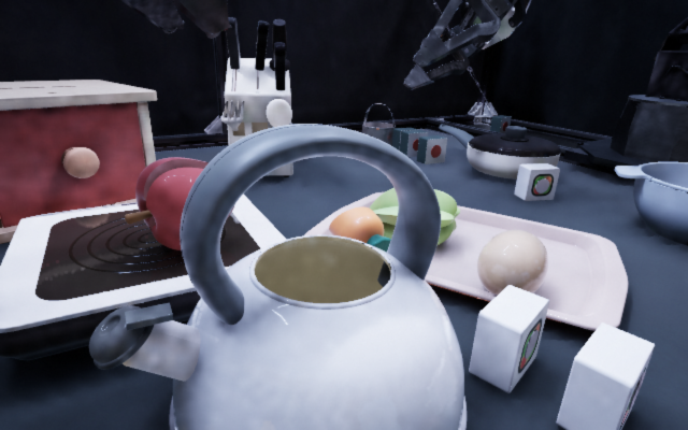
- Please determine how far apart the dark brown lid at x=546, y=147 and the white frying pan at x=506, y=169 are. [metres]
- About 0.055m.
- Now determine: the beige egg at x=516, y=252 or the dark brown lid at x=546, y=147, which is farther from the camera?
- The dark brown lid is further.
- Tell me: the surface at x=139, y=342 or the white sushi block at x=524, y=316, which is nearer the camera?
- Going with the surface at x=139, y=342.
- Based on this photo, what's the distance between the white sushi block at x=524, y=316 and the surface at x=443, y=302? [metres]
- They're about 0.077m apart.
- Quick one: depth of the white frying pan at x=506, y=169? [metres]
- Somewhere near 0.514m.
